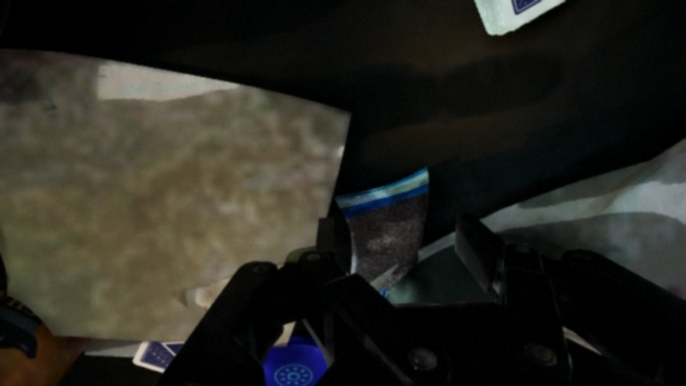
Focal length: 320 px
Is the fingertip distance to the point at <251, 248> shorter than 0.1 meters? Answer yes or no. yes
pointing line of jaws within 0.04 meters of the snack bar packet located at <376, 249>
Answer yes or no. yes
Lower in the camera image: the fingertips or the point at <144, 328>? the point at <144, 328>
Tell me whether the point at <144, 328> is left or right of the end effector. left
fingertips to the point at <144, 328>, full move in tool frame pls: 0.148 meters to the left / 0.070 meters down / 0.013 meters forward
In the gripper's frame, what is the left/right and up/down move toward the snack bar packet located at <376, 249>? 0.006 meters to the left / 0.019 meters down
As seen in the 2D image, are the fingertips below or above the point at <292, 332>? above
